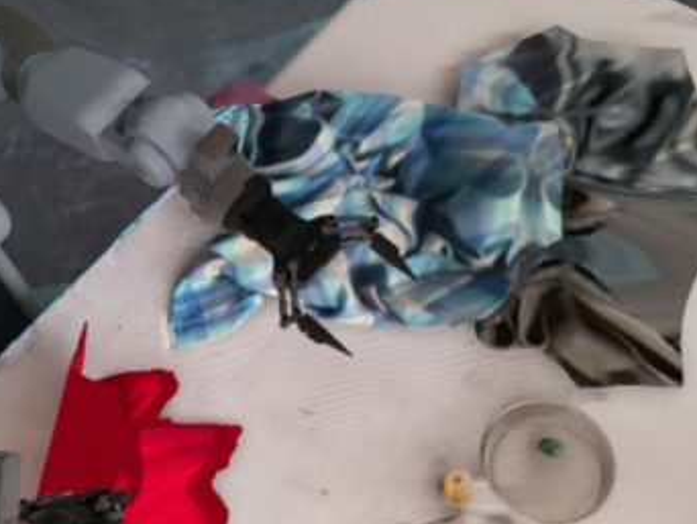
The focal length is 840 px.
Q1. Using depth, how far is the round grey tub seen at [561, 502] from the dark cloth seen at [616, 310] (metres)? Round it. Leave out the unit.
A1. 0.20

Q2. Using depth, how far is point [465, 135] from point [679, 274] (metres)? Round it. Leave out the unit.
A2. 0.27

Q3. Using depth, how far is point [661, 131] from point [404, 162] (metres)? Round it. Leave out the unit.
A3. 0.29

